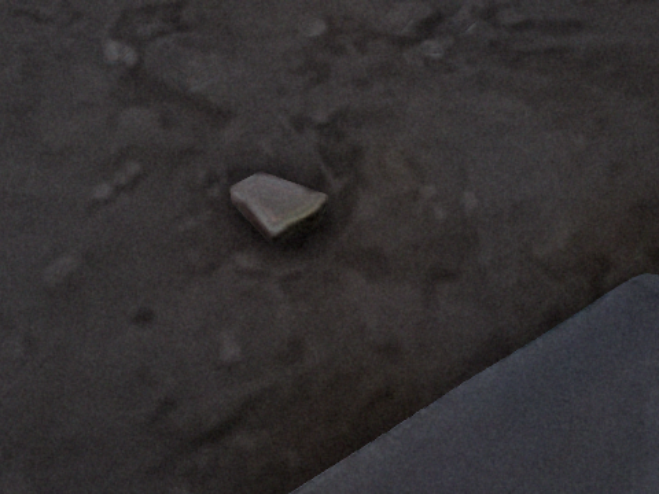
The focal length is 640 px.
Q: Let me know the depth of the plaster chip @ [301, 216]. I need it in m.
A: 0.204 meters.
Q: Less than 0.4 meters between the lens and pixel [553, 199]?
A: Yep.
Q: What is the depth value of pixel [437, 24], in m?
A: 0.272 meters.
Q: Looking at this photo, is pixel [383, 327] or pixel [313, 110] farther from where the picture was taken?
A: Pixel [313, 110].
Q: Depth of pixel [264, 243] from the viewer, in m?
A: 0.209 meters.
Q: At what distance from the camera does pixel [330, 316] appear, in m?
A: 0.196 meters.
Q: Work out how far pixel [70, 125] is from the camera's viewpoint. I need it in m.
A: 0.233 meters.
